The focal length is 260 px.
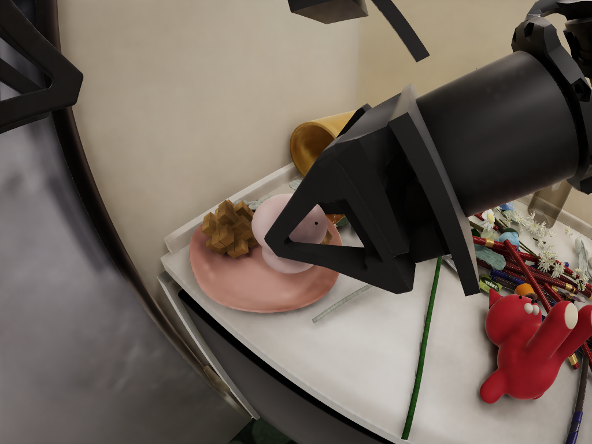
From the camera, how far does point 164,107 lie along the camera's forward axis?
0.680ft

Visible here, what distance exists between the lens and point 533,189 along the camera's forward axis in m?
0.068

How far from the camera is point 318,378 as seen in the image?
167 millimetres

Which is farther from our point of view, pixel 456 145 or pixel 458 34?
pixel 458 34

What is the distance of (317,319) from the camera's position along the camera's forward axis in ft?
0.656

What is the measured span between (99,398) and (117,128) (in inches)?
13.63

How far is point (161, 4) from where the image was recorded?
0.150 metres

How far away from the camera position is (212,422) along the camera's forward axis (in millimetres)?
522

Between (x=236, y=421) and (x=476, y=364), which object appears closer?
(x=476, y=364)

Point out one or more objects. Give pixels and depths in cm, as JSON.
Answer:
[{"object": "dark red rod", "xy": [561, 285], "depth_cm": 19.0}, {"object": "red toy cat", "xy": [526, 370], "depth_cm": 11.0}, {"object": "white flower sprig", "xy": [541, 229], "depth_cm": 27.1}, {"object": "wooden puzzle", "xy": [235, 224], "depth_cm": 24.0}, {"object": "artificial flower", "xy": [409, 423], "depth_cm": 12.8}]

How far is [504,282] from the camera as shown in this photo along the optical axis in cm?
21.6

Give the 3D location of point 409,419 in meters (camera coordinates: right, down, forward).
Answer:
(0.079, 0.137, 0.130)

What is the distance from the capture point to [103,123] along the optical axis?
0.164 meters

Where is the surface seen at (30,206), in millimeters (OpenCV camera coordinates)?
(-212, -13, 127)

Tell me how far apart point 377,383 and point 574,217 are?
0.514 m

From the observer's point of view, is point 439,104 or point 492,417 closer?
point 439,104

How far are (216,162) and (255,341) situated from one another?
0.202 m

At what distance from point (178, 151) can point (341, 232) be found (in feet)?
0.668
